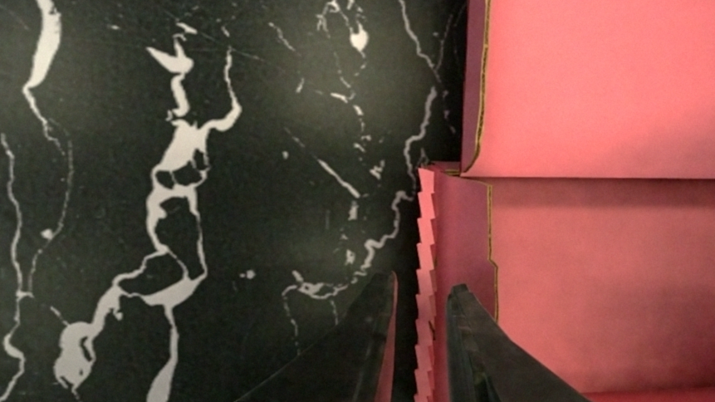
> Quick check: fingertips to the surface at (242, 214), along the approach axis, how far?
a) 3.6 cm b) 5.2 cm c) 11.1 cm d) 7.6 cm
a
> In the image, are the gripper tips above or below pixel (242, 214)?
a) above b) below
b
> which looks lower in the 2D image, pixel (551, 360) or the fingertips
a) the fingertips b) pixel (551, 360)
b
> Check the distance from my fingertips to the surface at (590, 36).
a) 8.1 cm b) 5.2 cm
a
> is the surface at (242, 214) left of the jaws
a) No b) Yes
b
